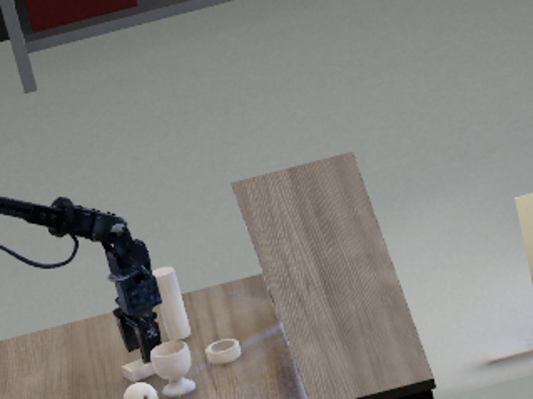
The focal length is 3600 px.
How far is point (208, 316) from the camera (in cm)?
470.8
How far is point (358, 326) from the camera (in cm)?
420.3
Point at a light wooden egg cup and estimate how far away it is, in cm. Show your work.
Pixel: (177, 353)
Edges: (165, 342), (183, 395)
Size in pixels = sqrt((183 - 165)^2 + (395 - 342)^2) = 56 px
Actual size: about 7.2 cm
Distance = focal length * actual size / size in pixels = 3600 * 7.2 / 56 = 462.9 cm
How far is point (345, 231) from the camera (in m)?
4.49
